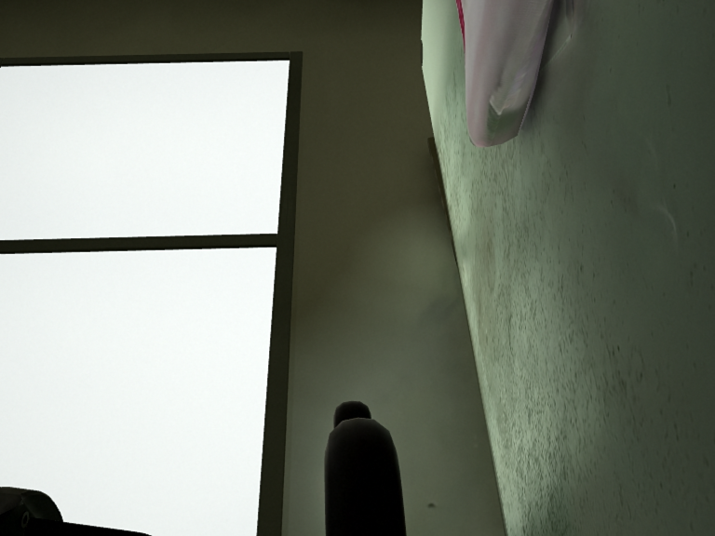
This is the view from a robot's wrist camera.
Need to know if pixel column 542, row 11 is further from the camera than pixel column 380, row 471. Reply YES or NO. YES
please estimate depth for pixel column 527, row 77 26.2 inches
I need to know if pixel column 488, row 111 is closer than 38 inches to the camera. Reply YES or NO. YES
Pixel column 473, row 32 vs pixel column 384, row 493: is the first one nearer the camera? Reply YES or NO. NO
What is the distance between the camera and pixel column 362, row 450? 4.5 inches
I'm wondering how far pixel column 473, row 32 is from pixel column 542, row 11. 3.6 inches
